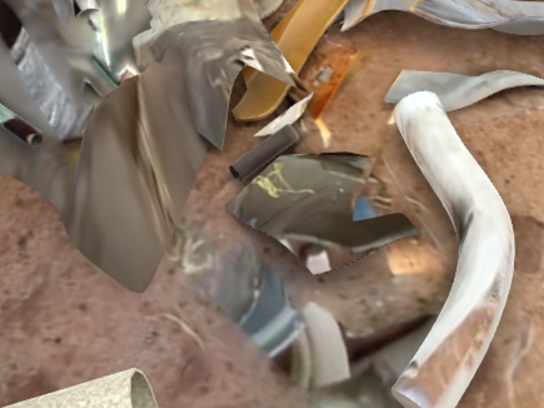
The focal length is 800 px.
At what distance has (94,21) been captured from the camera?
79.5cm

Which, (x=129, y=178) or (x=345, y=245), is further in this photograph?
(x=129, y=178)

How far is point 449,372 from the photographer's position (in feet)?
1.755

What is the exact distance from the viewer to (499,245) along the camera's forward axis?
57.8 cm

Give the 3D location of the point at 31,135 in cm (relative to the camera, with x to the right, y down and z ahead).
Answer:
(-20.2, -5.8, 70.1)

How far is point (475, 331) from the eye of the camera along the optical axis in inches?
21.54

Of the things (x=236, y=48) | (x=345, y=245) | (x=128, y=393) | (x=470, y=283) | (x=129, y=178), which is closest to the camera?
(x=128, y=393)

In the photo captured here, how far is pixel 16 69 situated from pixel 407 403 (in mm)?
463

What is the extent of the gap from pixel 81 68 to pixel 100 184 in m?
0.155

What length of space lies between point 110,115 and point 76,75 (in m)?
0.118

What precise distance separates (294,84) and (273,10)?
0.432ft

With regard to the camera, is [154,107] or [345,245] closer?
[345,245]

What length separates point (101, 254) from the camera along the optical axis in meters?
0.665

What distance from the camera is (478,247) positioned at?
0.581 meters

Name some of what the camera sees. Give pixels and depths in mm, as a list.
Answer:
- white curved pipe [482, 288]: 561 mm
- large broken pipe [209, 20]: 743 mm
- dark jagged sheet [317, 192]: 652 mm

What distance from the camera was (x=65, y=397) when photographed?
0.517m

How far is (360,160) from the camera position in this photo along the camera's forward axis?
0.658m

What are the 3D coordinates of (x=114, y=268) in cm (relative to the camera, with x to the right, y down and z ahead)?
(-12.5, 5.1, 65.9)
